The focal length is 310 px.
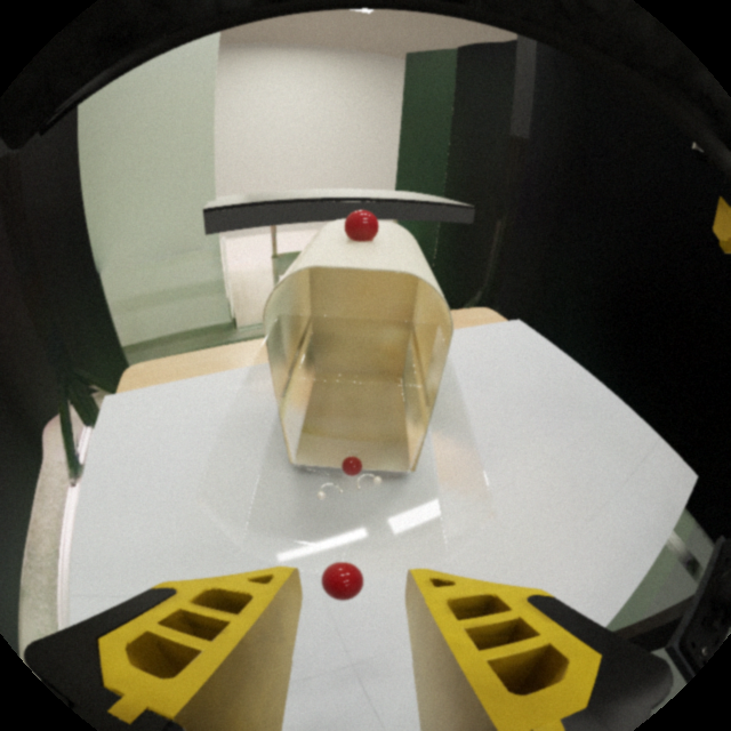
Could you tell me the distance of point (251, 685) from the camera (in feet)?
0.10

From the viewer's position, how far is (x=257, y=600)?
4.9 centimetres

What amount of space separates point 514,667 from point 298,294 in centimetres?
29.4

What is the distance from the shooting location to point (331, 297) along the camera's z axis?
1.130ft

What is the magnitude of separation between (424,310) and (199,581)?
0.28 meters

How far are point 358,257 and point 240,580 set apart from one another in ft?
0.57

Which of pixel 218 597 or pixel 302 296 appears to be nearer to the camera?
pixel 218 597

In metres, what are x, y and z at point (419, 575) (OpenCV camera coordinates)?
(0.014, 0.052, 0.065)

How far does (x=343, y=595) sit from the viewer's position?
0.10 m

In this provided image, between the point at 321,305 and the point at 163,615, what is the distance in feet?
1.10

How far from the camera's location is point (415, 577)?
6.4 centimetres

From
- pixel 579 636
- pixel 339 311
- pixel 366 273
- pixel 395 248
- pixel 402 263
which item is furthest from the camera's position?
pixel 339 311

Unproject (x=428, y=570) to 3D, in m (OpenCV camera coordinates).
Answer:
(0.016, 0.053, 0.067)

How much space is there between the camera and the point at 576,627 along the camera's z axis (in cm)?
3.0

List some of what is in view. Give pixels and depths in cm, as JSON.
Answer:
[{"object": "cream dome topped box", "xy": [310, 420], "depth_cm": 21.5}]

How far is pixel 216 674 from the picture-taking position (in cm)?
2.4

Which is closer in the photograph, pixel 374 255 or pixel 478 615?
pixel 478 615

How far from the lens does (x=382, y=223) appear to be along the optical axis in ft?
0.92
